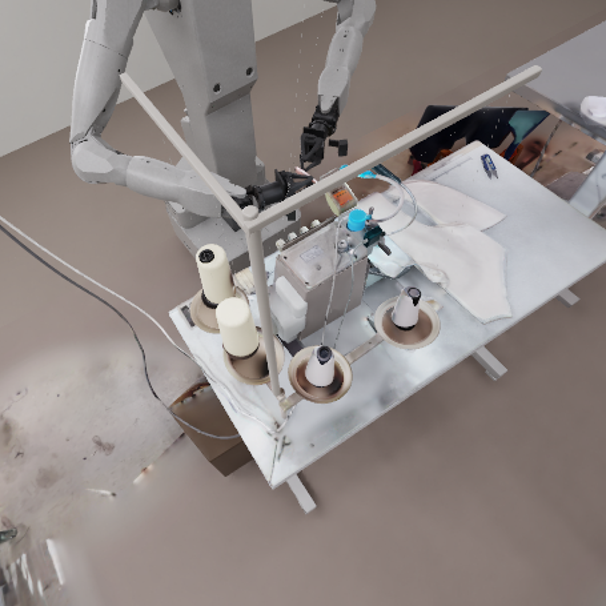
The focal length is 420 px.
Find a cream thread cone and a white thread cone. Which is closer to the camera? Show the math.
Cream thread cone: at (241, 334), depth ~ 74.8 cm
White thread cone: at (405, 320), depth ~ 85.3 cm
Compare the depths: 74.8 < 85.3
Closer: cream thread cone
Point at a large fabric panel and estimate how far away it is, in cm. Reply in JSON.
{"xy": [474, 279], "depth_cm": 109.7}
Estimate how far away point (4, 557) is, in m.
1.59
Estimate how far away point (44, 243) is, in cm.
235.2
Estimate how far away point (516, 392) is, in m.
1.70
